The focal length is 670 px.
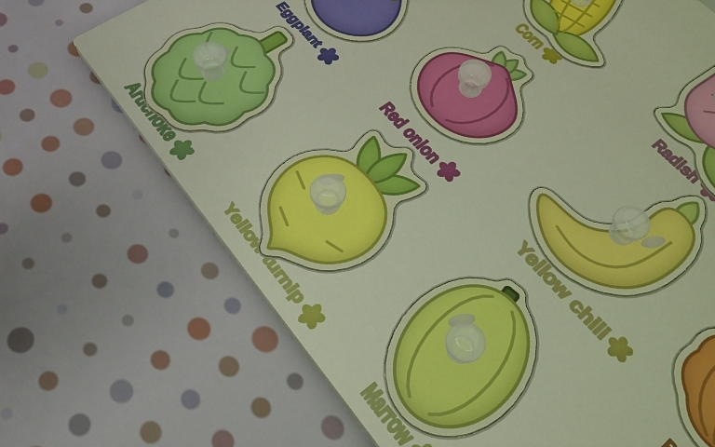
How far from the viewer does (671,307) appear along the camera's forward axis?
22.5 centimetres

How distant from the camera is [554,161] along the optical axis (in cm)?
24.8

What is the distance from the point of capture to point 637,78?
0.267 metres

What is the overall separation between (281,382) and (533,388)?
7.9 cm

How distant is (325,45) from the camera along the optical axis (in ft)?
0.874

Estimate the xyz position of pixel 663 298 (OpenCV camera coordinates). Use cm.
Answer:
(10.3, 2.5, 22.6)

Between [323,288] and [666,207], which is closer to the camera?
[323,288]

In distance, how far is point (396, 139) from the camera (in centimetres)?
24.9

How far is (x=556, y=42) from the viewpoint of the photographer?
0.273 m

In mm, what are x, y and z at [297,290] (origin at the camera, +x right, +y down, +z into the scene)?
(-20, 22, 220)

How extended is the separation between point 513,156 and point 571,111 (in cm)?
3.3

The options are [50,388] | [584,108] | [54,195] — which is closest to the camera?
[50,388]

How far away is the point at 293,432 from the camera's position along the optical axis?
8.15 inches

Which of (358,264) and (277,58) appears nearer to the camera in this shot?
(358,264)

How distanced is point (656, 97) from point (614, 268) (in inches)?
3.11

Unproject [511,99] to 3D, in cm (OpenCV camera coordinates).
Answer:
(5.9, -4.8, 25.9)

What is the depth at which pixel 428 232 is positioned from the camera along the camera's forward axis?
0.232 metres

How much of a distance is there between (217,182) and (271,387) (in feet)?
0.242

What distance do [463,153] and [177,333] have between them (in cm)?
11.9

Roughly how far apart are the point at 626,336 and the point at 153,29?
208 millimetres

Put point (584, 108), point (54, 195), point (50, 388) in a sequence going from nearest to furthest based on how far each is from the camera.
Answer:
1. point (50, 388)
2. point (54, 195)
3. point (584, 108)

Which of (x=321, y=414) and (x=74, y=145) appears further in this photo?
(x=74, y=145)

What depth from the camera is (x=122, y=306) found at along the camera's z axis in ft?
0.728
